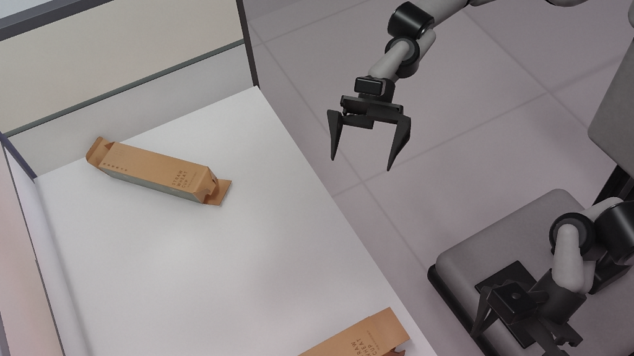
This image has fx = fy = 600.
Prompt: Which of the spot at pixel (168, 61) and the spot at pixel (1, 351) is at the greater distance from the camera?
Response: spot at pixel (168, 61)

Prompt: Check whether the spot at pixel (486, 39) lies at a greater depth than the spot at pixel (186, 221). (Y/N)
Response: Y

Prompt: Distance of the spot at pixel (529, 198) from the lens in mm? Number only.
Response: 1966

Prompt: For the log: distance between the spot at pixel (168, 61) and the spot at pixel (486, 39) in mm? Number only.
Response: 1609

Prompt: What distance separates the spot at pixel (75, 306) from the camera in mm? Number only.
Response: 1039

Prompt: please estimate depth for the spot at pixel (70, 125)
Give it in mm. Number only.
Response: 1147

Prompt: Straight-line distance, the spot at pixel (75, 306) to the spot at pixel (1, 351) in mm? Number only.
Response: 408

